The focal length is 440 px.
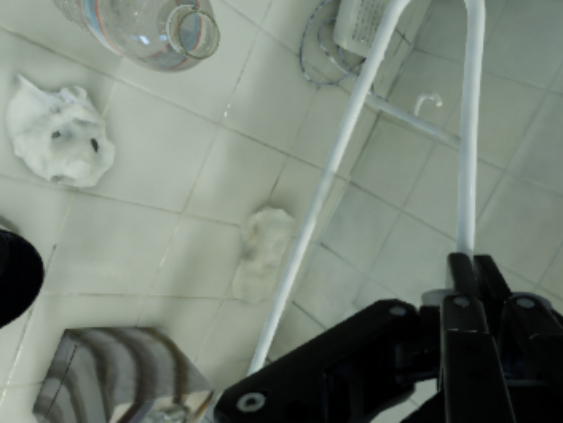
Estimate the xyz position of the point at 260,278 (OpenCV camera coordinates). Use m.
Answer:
(-0.022, 0.100, 0.644)

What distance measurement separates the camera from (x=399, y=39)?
2.101ft

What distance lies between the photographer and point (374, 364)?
12.0 cm

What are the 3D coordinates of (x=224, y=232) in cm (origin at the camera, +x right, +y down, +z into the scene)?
(-6.4, 3.1, 59.4)

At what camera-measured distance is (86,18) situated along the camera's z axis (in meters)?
0.321

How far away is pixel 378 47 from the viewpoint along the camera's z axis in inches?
7.24

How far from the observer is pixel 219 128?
1.741 feet

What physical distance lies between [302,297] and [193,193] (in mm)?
273

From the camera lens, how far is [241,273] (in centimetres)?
64.1

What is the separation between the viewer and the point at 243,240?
0.617 m

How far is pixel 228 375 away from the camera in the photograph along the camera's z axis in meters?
0.721

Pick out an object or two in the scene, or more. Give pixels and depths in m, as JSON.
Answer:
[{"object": "striped tissue box", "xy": [102, 398], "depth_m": 0.449}, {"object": "white hanger", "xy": [474, 51], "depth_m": 0.154}]

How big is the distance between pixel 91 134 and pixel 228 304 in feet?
1.015

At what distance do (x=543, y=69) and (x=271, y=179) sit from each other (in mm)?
377
